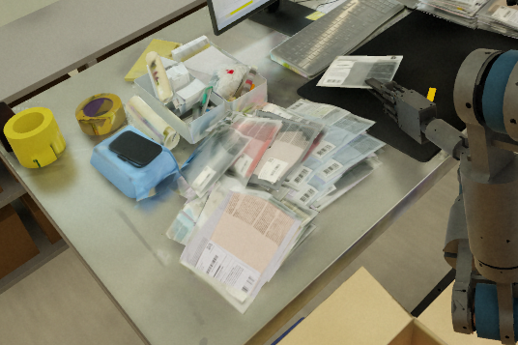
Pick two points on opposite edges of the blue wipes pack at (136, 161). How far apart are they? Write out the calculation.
True size ~ 13.2 cm
Edge pixels: (115, 185), (155, 141)
Apparent size = sqrt((155 - 115)**2 + (185 - 141)**2) = 59 px
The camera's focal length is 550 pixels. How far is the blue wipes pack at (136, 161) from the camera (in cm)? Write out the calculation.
Distance = focal length * true size / apparent size = 550 * 13.2 / 59 = 123.1 cm
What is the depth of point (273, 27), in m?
1.683
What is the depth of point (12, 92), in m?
1.762
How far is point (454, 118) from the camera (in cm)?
125.6
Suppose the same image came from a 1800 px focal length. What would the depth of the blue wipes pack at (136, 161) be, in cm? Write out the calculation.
Distance = focal length * true size / apparent size = 1800 * 13.2 / 59 = 402.7 cm
